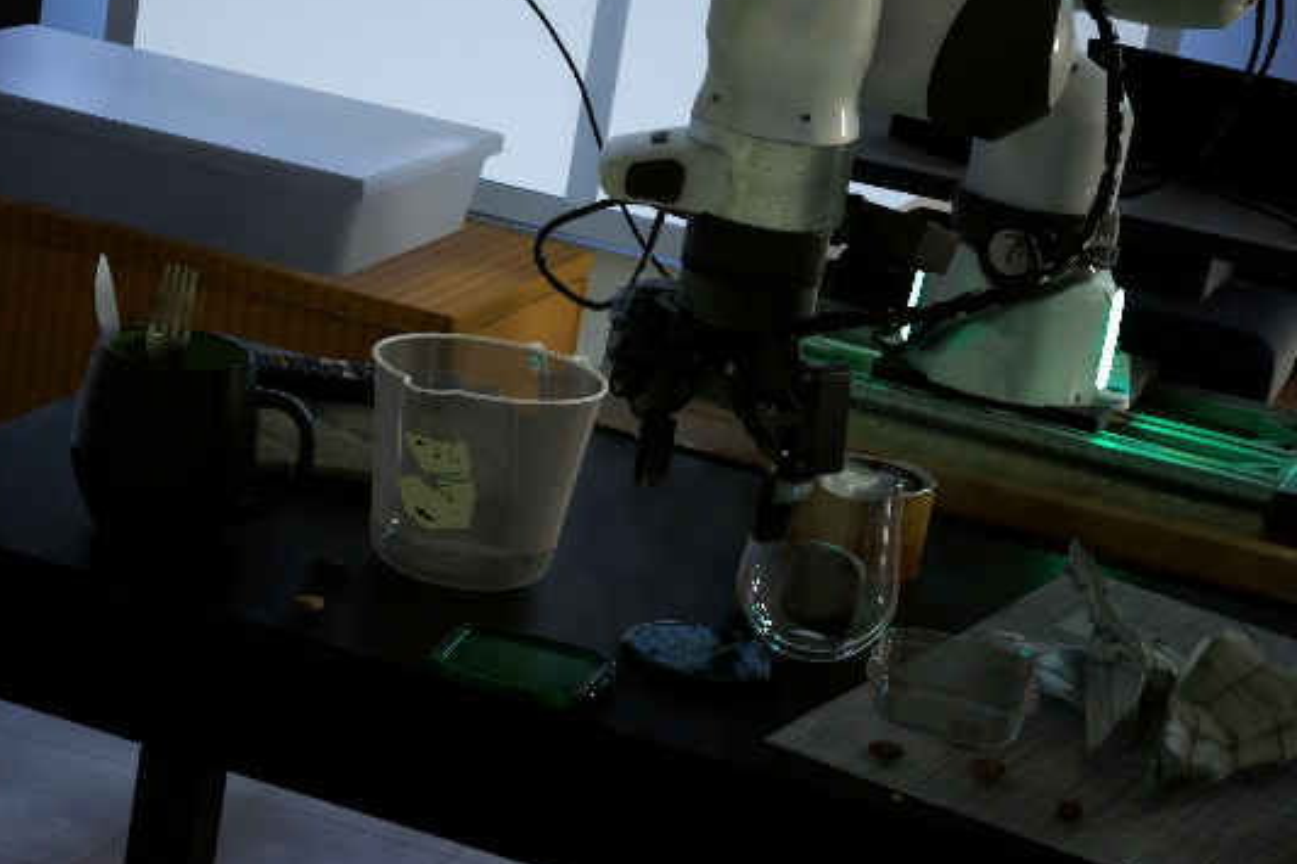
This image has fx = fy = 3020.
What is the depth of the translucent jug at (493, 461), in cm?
170.5
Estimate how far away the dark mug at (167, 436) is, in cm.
170.8
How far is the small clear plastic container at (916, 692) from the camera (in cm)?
158.9
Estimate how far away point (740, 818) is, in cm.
154.8
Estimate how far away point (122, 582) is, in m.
1.640
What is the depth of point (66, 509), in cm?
173.9
